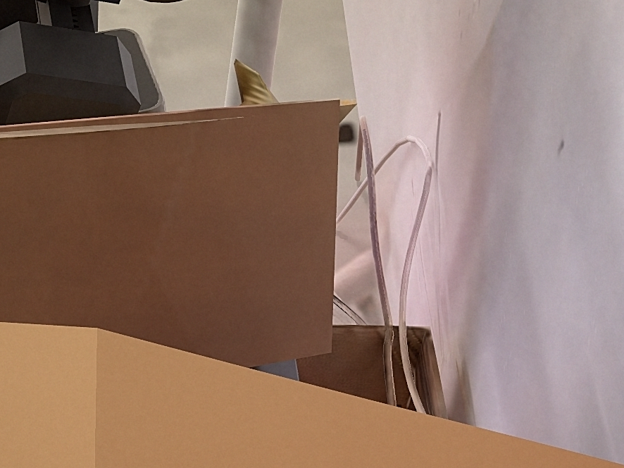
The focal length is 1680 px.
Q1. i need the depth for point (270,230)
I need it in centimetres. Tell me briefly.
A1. Point (270,230) sits about 73.2 cm away.

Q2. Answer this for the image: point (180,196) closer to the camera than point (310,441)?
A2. No

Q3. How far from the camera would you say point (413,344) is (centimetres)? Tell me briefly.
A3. Its depth is about 148.3 cm.

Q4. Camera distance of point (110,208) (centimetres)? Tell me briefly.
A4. Looks like 69.8 cm.

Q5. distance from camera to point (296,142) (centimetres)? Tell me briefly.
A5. Depth: 71.6 cm.

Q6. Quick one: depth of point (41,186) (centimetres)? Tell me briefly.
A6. Somewhere near 68.2 cm.

